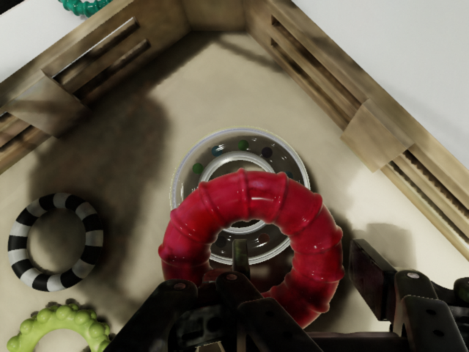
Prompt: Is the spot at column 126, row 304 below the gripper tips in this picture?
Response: Yes.

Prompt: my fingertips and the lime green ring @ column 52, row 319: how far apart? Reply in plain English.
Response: From the fingertips, the distance to the lime green ring @ column 52, row 319 comes to 146 mm.

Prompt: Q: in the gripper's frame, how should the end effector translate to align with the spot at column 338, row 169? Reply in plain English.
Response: To face the spot at column 338, row 169 head-on, the hand should translate 34 mm right and 36 mm up.

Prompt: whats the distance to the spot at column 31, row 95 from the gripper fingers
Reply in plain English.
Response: The spot at column 31, row 95 lies roughly 170 mm from the fingertips.

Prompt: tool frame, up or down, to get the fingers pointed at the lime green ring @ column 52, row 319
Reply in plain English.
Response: For pointing at the lime green ring @ column 52, row 319, the required vertical shift in gripper coordinates is down.

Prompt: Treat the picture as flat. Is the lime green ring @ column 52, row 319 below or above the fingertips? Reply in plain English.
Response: The lime green ring @ column 52, row 319 appears below the fingertips in the picture.

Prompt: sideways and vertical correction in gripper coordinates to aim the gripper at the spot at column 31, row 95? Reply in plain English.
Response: Aligning the claw with the spot at column 31, row 95 in the end effector's frame takes 145 mm left and 81 mm up.

